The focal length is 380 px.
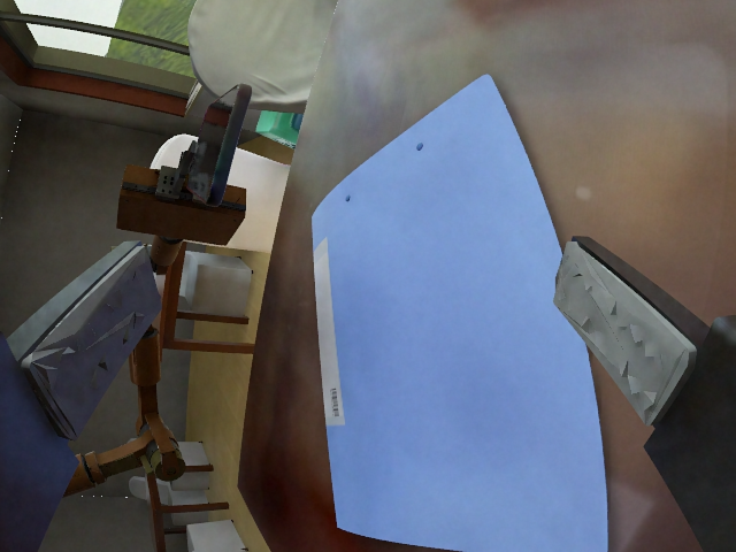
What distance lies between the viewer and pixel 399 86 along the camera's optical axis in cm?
33.1

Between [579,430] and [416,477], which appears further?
[416,477]

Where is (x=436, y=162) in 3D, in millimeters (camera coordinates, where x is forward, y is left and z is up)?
(261, -49, 81)

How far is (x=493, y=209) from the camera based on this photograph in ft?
0.728

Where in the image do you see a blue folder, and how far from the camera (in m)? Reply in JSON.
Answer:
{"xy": [476, 240], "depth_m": 0.229}

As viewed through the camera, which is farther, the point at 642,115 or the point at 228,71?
the point at 228,71

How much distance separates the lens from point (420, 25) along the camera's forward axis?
0.316m

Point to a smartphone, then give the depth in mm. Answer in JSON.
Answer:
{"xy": [221, 131], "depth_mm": 248}

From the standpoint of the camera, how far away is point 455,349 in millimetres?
231

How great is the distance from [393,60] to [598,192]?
0.866 feet

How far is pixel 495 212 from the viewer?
221 millimetres

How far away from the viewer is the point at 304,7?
2.547 ft

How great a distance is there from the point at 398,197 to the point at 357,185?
56 millimetres

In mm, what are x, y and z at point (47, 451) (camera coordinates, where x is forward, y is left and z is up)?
(36, 45, -24)

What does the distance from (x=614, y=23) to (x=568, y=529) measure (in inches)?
11.42

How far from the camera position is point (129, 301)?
0.198 ft

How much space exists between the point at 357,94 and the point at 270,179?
41.85 inches

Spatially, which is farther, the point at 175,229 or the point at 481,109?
the point at 175,229

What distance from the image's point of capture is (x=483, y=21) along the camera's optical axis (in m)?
0.249
